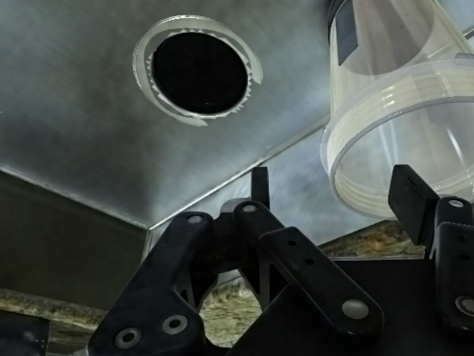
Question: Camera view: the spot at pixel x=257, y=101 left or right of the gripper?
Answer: Left

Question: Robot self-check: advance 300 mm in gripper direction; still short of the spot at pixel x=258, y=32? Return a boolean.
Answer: False

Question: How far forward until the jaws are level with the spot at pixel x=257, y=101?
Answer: Around 19.0 cm

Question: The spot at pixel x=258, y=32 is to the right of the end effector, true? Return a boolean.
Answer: False

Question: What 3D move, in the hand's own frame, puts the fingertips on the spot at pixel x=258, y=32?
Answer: 3.5 cm left, 5.9 cm up, 15.9 cm forward

